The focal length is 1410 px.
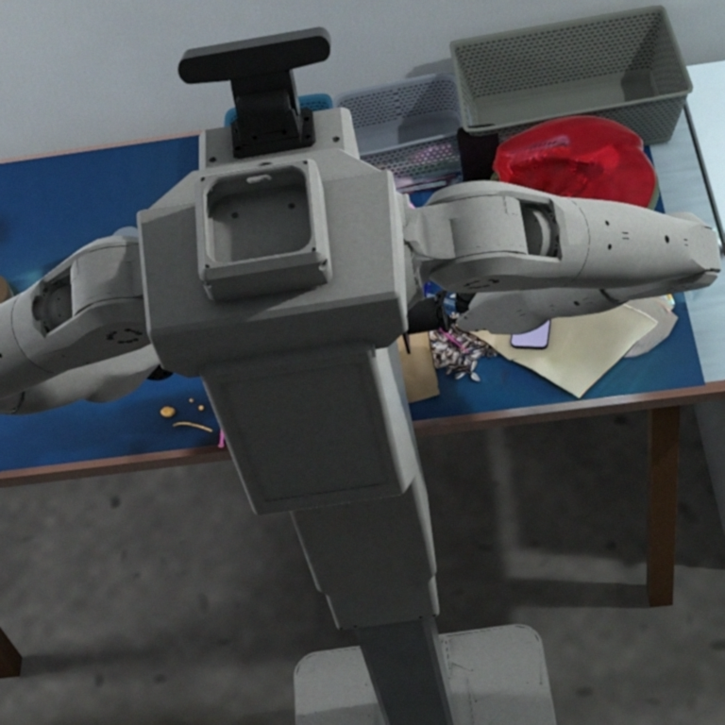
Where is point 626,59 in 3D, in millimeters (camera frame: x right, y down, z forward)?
(530, -609, 2825)

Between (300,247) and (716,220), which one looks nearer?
(300,247)

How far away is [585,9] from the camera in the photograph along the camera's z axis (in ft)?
9.196

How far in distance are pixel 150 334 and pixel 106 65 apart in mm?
1581

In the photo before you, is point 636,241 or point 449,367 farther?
point 449,367

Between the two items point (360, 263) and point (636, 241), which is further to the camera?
point (636, 241)

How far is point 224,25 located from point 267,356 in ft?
4.942

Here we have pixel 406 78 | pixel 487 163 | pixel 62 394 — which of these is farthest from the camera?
pixel 406 78

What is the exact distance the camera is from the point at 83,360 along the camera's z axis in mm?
1748

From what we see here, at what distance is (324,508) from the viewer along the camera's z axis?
196.9 centimetres

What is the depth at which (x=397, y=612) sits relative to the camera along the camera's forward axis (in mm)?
2208

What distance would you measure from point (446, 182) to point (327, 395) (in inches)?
51.93

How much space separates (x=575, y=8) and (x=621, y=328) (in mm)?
731

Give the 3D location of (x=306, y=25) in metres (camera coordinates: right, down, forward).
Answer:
(-0.112, -0.671, 2.806)

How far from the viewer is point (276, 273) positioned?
139.1 centimetres

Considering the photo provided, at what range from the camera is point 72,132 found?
9.832 feet

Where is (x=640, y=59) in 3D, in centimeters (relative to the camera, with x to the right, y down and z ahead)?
(55.9, -61.0, 282.6)

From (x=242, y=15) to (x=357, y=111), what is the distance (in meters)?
0.295

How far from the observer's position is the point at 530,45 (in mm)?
2794

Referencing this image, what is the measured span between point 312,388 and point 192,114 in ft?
5.269

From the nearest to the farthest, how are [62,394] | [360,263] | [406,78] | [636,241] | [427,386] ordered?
1. [360,263]
2. [636,241]
3. [62,394]
4. [427,386]
5. [406,78]

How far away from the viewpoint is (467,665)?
9.087 ft

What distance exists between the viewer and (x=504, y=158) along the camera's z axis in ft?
8.412
